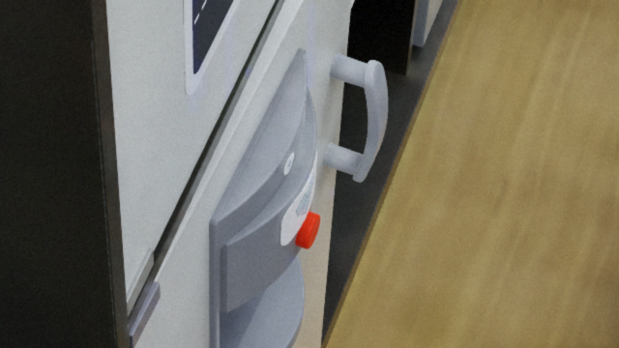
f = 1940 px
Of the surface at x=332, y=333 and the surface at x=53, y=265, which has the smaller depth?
the surface at x=53, y=265
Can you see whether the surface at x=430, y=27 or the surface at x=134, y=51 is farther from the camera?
the surface at x=430, y=27
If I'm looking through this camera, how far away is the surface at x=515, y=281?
5.0ft
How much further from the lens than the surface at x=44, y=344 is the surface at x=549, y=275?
2.4ft
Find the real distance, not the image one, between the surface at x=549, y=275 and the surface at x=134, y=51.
2.9ft
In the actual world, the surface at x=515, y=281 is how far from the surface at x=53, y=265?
2.7ft
